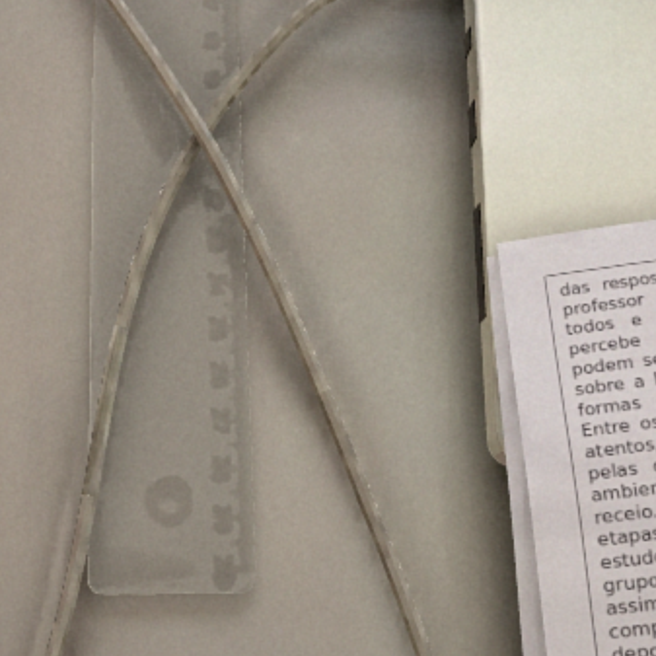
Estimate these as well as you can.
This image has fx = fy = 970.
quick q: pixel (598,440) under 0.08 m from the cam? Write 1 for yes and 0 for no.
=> 0
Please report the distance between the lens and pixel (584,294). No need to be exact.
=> 0.20 m.
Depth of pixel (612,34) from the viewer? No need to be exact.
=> 0.22 m.
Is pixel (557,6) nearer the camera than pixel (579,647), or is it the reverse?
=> Pixel (579,647).
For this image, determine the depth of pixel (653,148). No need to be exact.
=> 0.21 m.
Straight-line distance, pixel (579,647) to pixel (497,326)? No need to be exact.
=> 0.06 m.
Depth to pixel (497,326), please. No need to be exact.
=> 0.19 m.
